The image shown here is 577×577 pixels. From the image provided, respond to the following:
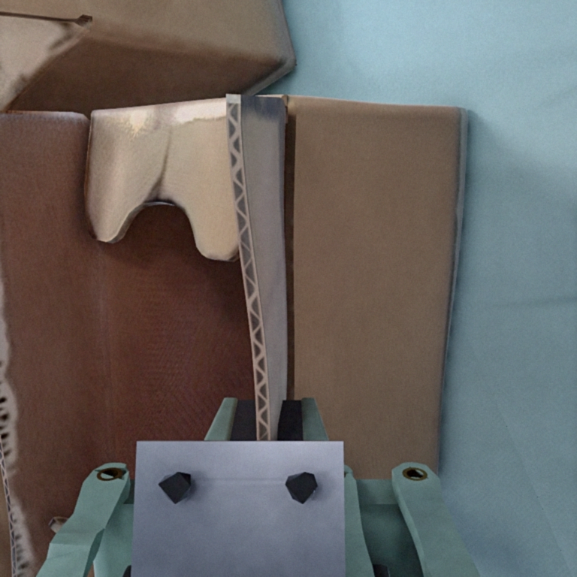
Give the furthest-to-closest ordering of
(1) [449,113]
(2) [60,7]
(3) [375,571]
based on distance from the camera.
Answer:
(1) [449,113] → (2) [60,7] → (3) [375,571]

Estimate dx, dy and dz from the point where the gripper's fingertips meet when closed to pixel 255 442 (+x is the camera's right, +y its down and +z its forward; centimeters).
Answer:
(0.2, -2.8, -12.2)

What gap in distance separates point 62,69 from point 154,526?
26.5 centimetres

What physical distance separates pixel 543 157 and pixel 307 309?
0.15 m

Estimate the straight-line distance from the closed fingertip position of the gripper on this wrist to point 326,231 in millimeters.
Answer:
76

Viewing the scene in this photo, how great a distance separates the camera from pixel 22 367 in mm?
252

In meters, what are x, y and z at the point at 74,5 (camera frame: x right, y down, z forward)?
(-0.089, -0.118, 0.252)

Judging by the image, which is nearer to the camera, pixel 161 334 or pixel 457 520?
pixel 161 334

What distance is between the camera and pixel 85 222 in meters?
0.27

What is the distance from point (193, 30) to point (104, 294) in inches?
5.43

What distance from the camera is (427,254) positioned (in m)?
0.29

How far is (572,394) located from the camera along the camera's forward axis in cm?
29.5

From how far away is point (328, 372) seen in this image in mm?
241

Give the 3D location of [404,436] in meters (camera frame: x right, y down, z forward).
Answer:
(0.059, 0.075, 0.306)

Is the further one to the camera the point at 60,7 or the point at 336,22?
the point at 336,22

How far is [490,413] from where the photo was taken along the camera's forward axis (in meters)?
0.32

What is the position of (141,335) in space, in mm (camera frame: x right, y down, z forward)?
(-74, 24, 303)

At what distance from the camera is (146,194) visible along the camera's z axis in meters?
0.24

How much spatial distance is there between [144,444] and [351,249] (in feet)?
0.56

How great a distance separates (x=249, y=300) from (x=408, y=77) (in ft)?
0.69

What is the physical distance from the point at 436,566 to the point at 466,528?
257mm

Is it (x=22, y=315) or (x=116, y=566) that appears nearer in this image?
(x=116, y=566)

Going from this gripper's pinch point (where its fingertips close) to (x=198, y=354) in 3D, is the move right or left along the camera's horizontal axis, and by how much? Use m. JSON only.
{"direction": "left", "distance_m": 0.043}

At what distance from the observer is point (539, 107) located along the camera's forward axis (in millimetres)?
282

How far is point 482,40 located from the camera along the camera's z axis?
0.960 feet

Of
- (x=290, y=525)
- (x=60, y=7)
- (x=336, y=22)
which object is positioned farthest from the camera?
(x=336, y=22)

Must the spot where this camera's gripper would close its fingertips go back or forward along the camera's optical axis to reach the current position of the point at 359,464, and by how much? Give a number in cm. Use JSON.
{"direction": "forward", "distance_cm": 7.3}
